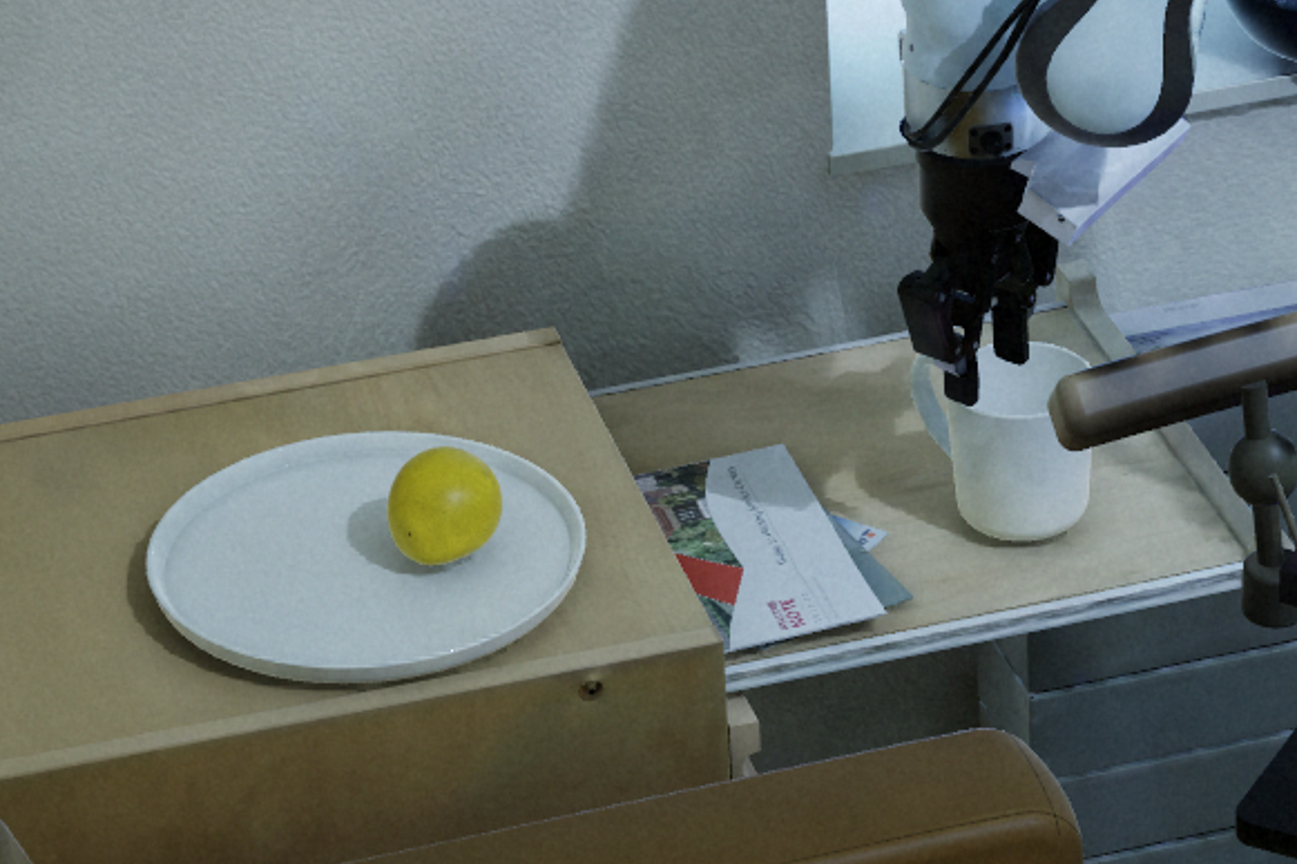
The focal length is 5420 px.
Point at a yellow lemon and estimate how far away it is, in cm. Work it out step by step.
Position in the image: (436, 528)
Edge pixels: (444, 446), (444, 562)
Span in pixels = 562 - 446 = 116 px
Real span ≈ 7.1 cm
Depth = focal length * real span / span in pixels = 5420 * 7.1 / 116 = 331.7 cm
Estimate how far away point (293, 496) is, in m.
3.326
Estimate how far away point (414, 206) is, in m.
3.563
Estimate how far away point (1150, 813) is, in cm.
379.3
